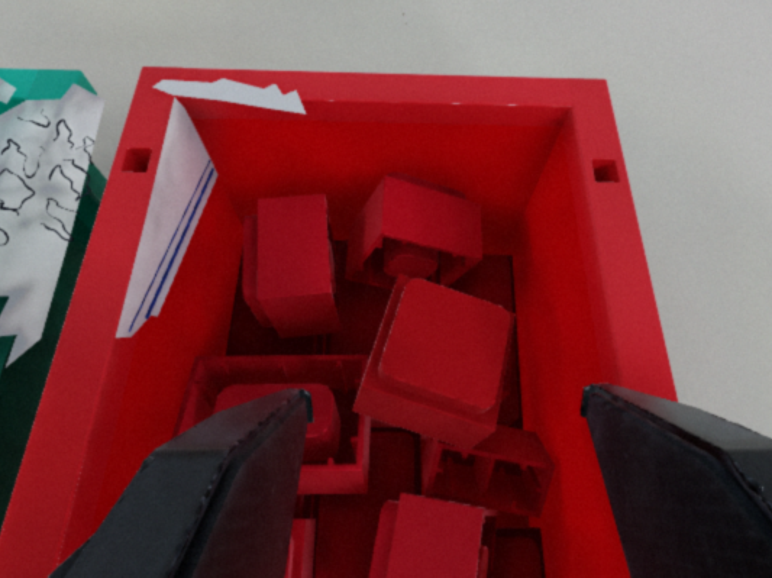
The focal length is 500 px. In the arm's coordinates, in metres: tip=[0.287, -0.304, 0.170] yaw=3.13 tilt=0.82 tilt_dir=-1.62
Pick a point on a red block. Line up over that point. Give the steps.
Red block: pixel (429, 368)
Going straight down, the gripper lands at: (414, 467)
Offset right in the image ≈ 0.001 m
Offset up in the image ≈ 0.016 m
Image right, in the arm's axes = (cos(yaw), sin(yaw)) = (cos(3.13), sin(3.13)) = (-1.000, 0.012)
Image up, in the arm's axes = (-sin(yaw), cos(yaw)) = (-0.012, -1.000)
Move = offset right · image right + offset up · image up = 0.001 · (-1.000, 0.012) + 0.016 · (-0.012, -1.000) = (-0.001, -0.016) m
Goal = tip + move = (0.287, -0.304) + (-0.001, -0.016) = (0.286, -0.320) m
Length of the move = √((-0.001)² + (-0.016)²) = 0.016 m
Lined up before moving (within 0.02 m)? 0.016 < 0.02, so yes
